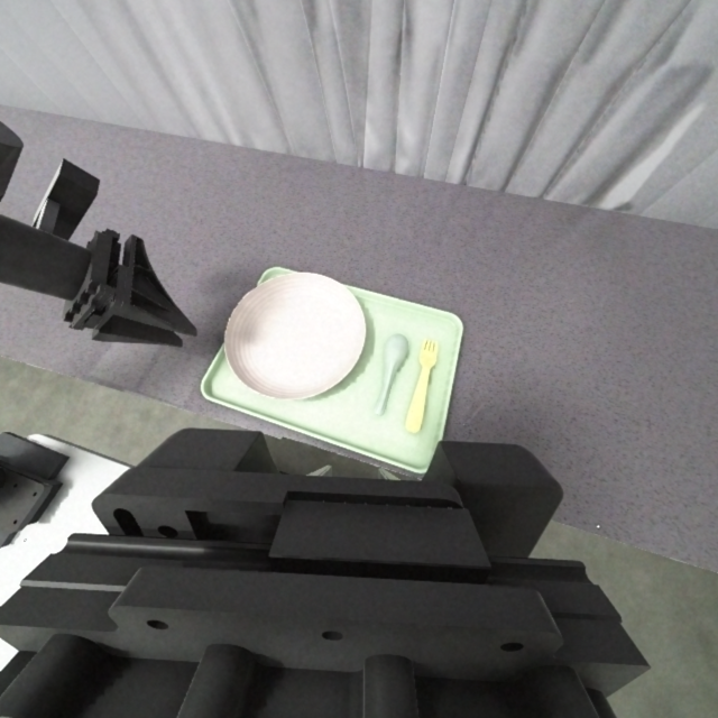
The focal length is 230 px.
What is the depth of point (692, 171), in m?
0.416
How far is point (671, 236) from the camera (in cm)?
46.2
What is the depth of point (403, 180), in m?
0.524
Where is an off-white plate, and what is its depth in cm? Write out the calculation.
Location: (282, 336)
Edge pixels: (245, 385), (344, 287)
Size in the image = sqrt((344 - 245)^2 + (385 - 287)^2) = 139 px
Actual size ≈ 22.3 cm
Depth = focal length * actual size / size in the image = 230 * 22.3 / 139 = 36.9 cm
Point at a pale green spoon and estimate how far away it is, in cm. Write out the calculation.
Location: (394, 356)
Edge pixels: (379, 415), (400, 333)
Size in the image = sqrt((400 - 379)^2 + (415 - 333)^2) = 85 px
Actual size ≈ 13.7 cm
Depth = focal length * actual size / size in the image = 230 * 13.7 / 85 = 37.1 cm
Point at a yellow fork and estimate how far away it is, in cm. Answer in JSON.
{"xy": [417, 407], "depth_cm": 33.5}
